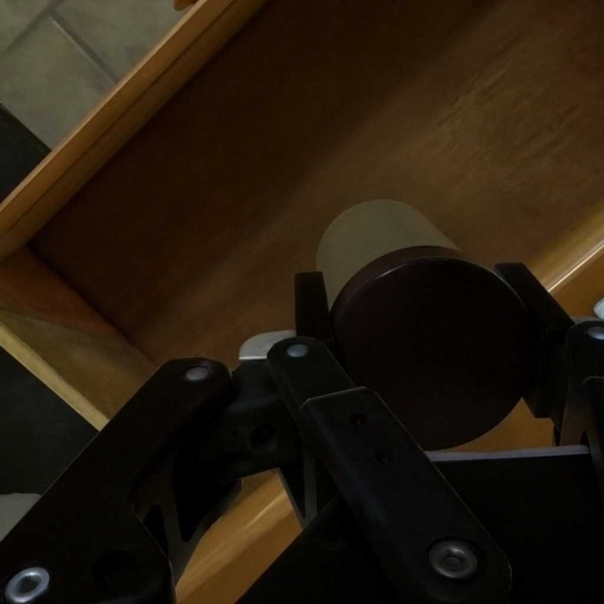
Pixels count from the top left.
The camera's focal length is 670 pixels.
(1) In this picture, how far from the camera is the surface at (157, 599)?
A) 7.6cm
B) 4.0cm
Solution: A)
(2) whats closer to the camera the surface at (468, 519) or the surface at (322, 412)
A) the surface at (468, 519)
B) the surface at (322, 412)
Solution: A)
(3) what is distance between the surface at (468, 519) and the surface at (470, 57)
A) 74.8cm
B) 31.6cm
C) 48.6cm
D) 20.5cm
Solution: C)
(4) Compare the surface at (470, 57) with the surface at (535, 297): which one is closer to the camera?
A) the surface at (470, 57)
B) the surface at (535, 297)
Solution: B)
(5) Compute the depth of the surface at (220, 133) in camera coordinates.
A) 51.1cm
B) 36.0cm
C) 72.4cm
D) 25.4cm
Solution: A)
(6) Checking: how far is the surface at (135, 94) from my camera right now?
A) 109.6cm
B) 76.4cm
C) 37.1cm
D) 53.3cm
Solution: C)
